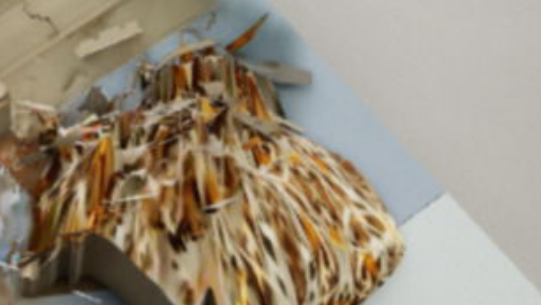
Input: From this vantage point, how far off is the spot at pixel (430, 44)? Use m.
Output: 4.10
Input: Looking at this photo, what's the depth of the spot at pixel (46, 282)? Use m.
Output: 2.91
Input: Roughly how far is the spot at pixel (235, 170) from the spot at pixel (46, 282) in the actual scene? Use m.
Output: 0.32
